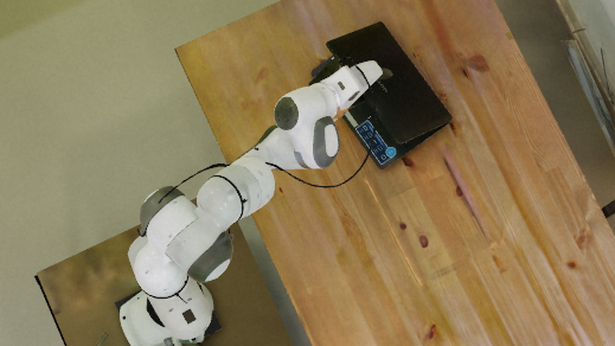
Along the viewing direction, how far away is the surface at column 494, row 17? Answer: Approximately 4.52 m
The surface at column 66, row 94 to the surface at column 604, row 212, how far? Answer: Approximately 1.63 m
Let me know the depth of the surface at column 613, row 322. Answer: Approximately 4.35 m
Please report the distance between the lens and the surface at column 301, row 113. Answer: Approximately 4.07 m
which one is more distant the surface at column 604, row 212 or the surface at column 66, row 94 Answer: The surface at column 66, row 94
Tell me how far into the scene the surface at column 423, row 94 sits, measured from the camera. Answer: Approximately 4.43 m
